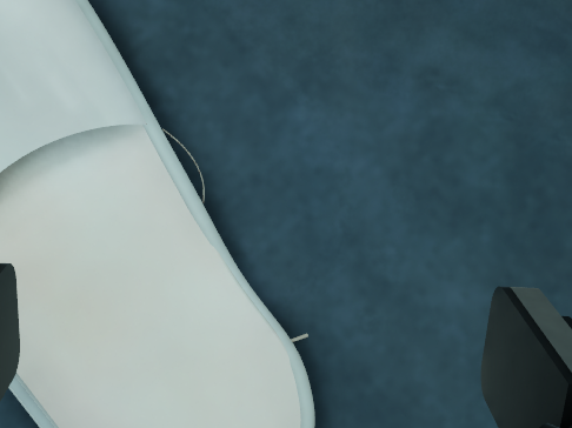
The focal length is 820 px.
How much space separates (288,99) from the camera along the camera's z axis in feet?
0.90

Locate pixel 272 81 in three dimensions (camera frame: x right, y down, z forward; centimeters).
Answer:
(-0.5, -4.4, 27.5)

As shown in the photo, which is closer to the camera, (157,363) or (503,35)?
(157,363)

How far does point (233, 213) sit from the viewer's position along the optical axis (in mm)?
269

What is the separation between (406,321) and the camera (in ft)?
0.88

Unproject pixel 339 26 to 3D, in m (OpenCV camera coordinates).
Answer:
(0.018, -0.063, 0.279)

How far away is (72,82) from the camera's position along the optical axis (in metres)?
0.26

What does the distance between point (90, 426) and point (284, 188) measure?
98 millimetres

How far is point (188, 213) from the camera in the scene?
0.26 metres

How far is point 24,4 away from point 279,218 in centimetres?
10.6

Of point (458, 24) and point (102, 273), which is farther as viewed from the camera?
point (458, 24)

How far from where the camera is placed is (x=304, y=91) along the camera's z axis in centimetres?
27.6

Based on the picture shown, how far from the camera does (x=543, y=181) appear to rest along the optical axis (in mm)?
276

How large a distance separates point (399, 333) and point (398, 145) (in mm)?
62

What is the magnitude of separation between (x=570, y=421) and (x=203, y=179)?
17.5 cm

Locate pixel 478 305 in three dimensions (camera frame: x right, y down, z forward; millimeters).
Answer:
(63, 30, 269)

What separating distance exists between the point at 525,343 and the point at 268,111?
161mm

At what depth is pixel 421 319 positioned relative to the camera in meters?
0.27

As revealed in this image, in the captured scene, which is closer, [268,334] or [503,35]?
[268,334]

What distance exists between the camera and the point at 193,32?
276 millimetres

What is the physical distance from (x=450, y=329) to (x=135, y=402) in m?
0.10
